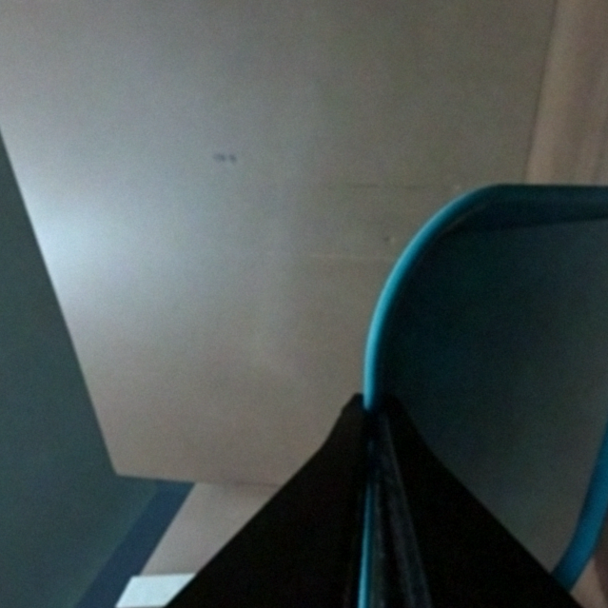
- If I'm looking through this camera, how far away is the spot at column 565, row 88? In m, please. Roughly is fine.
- The depth of the spot at column 565, row 88 is 0.27 m.
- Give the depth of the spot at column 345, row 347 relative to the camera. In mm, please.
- From the viewpoint of this photo, the spot at column 345, row 347 is 619 mm away.
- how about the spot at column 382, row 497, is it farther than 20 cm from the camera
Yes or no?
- No
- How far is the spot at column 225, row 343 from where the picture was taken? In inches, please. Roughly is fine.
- Seen from the camera, the spot at column 225, row 343 lies at a depth of 27 in.
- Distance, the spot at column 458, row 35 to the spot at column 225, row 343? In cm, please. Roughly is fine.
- In the real scene, the spot at column 458, row 35 and the spot at column 225, row 343 are separated by 71 cm, point to point.
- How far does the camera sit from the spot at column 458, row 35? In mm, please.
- Relative to the camera, the spot at column 458, row 35 sits at a depth of 325 mm.
